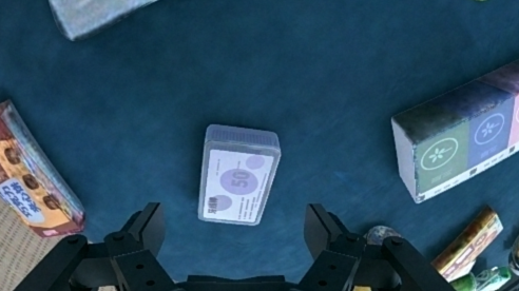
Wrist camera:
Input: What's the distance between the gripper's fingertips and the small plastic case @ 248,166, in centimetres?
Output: 7 cm.
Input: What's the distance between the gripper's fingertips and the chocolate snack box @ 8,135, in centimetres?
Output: 19 cm.
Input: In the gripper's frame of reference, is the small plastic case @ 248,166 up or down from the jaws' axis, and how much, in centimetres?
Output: Up: 1 cm.
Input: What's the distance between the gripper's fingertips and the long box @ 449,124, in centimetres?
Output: 18 cm.
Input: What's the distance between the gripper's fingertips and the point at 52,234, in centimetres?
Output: 23 cm.
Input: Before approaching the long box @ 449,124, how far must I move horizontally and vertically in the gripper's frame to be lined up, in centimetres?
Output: Right: 16 cm and up: 5 cm.
